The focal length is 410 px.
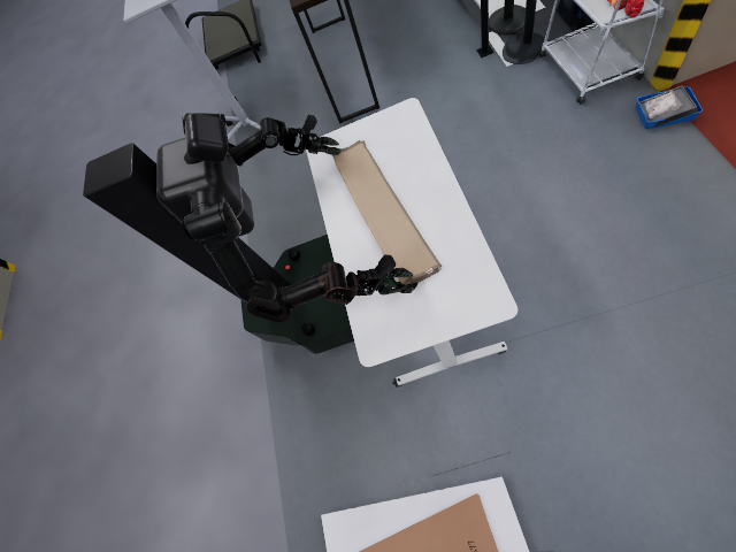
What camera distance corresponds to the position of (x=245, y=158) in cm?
176.8

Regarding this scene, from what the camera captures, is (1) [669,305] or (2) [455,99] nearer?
(1) [669,305]

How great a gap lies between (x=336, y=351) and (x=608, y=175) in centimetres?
191.8

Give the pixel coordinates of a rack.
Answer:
[574, 55]

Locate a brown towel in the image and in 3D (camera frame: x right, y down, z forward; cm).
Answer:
(396, 221), at (11.8, -22.9, 170.8)

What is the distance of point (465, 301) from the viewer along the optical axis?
1493mm

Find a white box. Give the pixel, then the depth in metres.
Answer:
(343, 528), 1.899 metres

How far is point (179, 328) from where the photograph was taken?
2.745 metres

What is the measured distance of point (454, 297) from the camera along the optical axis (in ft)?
4.958

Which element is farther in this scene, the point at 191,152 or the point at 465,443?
the point at 465,443

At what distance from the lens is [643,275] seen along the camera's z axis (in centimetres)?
212.4

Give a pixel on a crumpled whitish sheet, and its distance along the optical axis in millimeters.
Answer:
(657,104), 2433 millimeters

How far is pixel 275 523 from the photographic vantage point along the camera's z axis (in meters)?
2.072

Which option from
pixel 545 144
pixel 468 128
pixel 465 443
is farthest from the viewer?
pixel 468 128

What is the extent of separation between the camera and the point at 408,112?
1954mm

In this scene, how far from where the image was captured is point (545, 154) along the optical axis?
2.585 metres

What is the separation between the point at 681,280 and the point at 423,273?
146.5 cm

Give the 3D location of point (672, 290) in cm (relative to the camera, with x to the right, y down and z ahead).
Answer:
(153.7, 7.3, 205.8)

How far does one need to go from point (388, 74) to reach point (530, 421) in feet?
9.009

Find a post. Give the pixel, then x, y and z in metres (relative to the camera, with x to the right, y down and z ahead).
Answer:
[516,46], at (1.095, -1.687, 2.994)

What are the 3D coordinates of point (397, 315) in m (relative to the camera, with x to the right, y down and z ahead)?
(0.111, 0.150, 1.544)

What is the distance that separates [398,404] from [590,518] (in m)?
0.967
